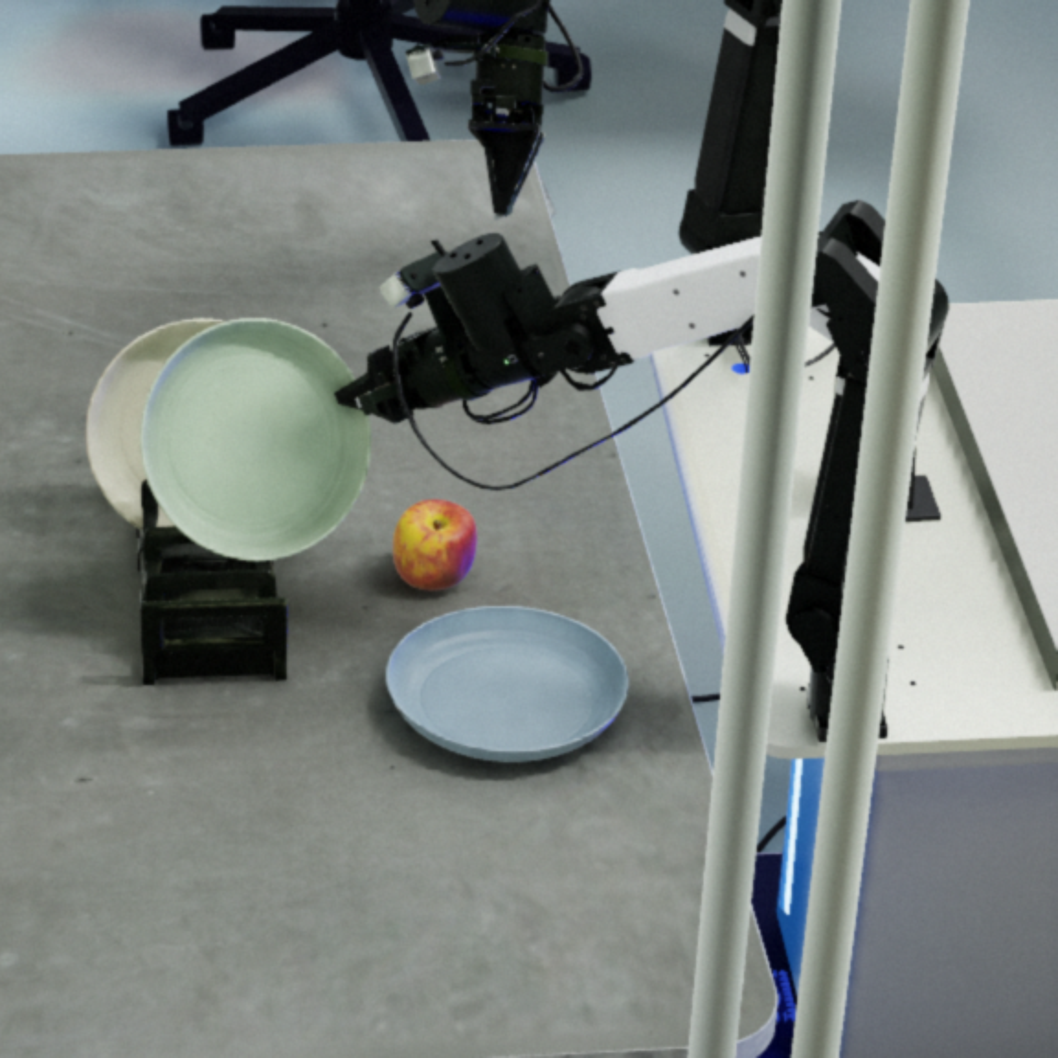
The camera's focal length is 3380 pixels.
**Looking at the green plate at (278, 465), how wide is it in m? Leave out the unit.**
0.19

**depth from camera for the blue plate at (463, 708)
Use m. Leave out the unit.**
2.72

